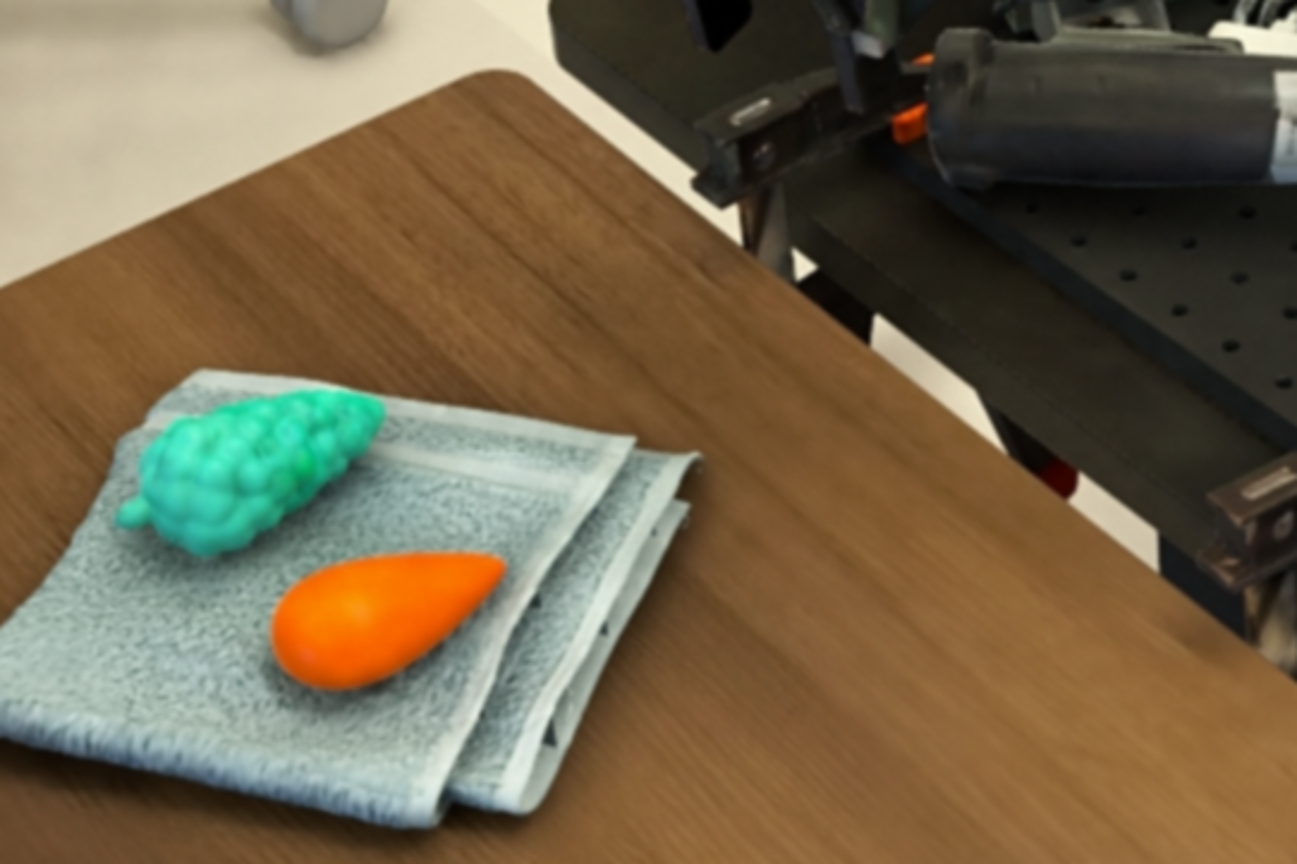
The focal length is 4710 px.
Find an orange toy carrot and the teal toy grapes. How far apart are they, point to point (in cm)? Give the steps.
Orange toy carrot: pixel (324, 642), depth: about 136.2 cm
Teal toy grapes: pixel (199, 475), depth: about 140.8 cm
Difference across the image: about 6.4 cm
Depth difference = 140.8 - 136.2 = 4.6 cm
Distance = sqrt(difference across the image^2 + depth difference^2) = sqrt(6.4^2 + 4.6^2) = 7.9 cm
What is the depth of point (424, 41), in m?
2.93
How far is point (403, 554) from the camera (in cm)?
142.8
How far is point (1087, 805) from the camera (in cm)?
134.7
